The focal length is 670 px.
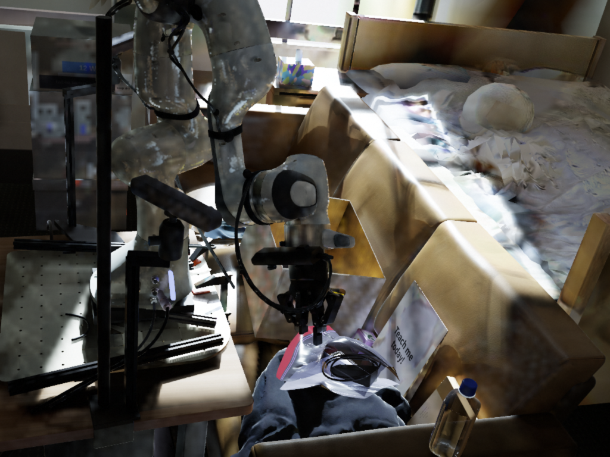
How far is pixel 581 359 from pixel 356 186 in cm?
104.4

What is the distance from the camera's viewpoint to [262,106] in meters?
2.896

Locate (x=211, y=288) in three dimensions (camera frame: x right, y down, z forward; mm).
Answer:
(-225, 144, 1601)

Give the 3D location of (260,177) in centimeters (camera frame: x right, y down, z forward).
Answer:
(-7.8, -9.0, 117.2)

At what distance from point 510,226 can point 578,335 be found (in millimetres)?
688

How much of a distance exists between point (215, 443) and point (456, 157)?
58.60 inches

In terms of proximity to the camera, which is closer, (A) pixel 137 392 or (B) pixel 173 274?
(A) pixel 137 392

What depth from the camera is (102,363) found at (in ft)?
3.869

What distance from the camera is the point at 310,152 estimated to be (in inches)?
104.70

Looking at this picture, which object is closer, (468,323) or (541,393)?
(541,393)

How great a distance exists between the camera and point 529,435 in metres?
1.391

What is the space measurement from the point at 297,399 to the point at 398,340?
366 millimetres

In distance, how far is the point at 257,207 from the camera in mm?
1167

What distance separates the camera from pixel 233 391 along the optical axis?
1.317 metres

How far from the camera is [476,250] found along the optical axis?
1.728 meters

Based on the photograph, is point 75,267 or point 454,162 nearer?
point 75,267

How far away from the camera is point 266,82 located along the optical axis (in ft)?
3.691
